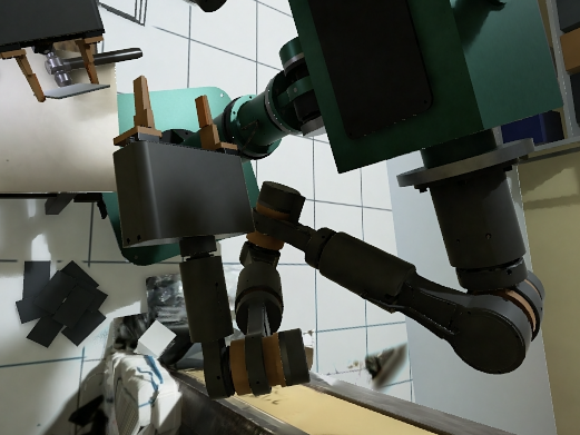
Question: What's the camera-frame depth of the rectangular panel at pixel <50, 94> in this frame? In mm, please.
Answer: Approximately 528 mm

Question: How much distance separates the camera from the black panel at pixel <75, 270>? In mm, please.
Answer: Approximately 1251 mm

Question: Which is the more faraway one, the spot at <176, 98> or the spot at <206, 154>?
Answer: The spot at <176, 98>

